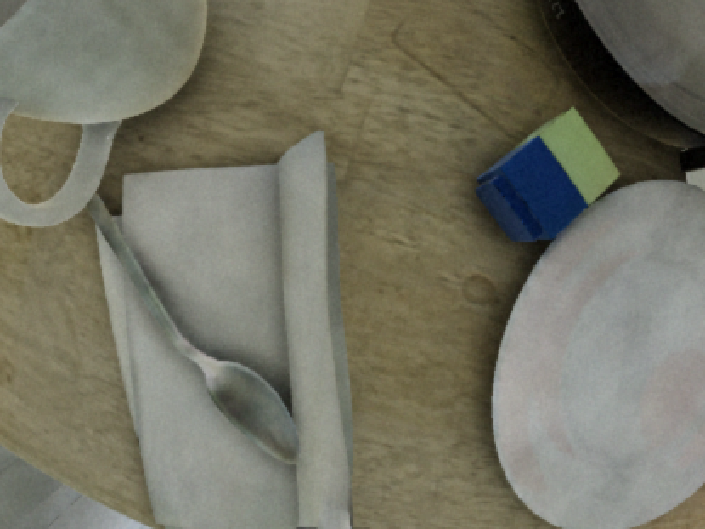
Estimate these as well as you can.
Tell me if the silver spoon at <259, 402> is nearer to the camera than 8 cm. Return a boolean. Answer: false
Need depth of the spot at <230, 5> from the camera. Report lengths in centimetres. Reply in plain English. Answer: The camera is 17.1 cm from the spot at <230, 5>.
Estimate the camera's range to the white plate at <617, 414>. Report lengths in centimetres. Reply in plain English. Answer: Its depth is about 17.6 cm.
